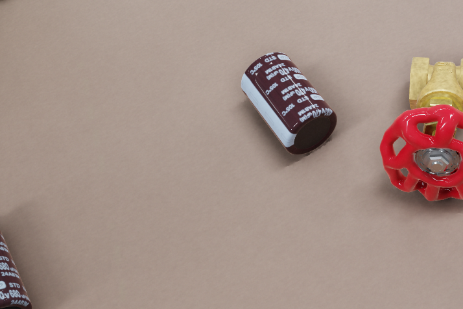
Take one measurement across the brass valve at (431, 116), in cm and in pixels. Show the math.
Real span ~ 7.1 cm
Edge pixels: (418, 57), (449, 197)
Apparent span = sqrt((449 - 418)**2 + (197 - 57)**2) = 143 px
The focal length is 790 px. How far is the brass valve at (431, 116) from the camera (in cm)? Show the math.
Distance from the camera = focal length * real span / apparent span = 790 * 7.1 / 143 = 39.2 cm
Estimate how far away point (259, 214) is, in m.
0.378
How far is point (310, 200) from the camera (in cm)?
37.9
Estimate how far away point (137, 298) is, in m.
0.361
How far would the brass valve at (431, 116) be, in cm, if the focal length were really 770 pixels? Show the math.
Distance from the camera = focal length * real span / apparent span = 770 * 7.1 / 143 = 38.2 cm
